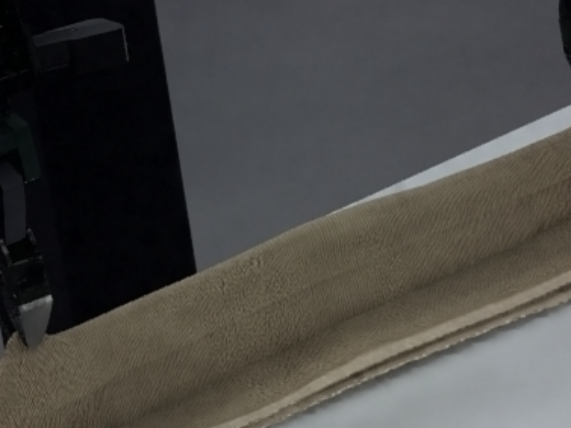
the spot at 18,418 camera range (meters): 2.30
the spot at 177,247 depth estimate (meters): 3.16
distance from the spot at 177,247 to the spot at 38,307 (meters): 0.89
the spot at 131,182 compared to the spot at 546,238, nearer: spot at 546,238
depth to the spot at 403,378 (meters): 2.40
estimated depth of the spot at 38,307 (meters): 2.27
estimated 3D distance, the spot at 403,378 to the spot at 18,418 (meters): 0.30
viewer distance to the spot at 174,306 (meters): 2.37
